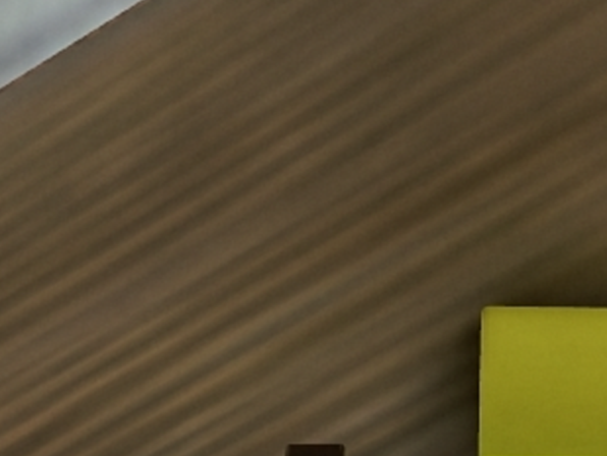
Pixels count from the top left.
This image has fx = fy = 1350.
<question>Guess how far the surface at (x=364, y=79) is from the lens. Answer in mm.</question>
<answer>Roughly 201mm</answer>
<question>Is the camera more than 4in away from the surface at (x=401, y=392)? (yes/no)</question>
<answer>Yes</answer>
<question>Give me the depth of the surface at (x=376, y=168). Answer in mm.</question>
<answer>Roughly 204mm</answer>
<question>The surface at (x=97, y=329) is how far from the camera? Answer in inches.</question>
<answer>Roughly 8.4in</answer>
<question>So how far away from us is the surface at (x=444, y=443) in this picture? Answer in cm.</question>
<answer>Roughly 21.4cm</answer>
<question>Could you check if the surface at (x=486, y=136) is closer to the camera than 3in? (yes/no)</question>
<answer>No</answer>
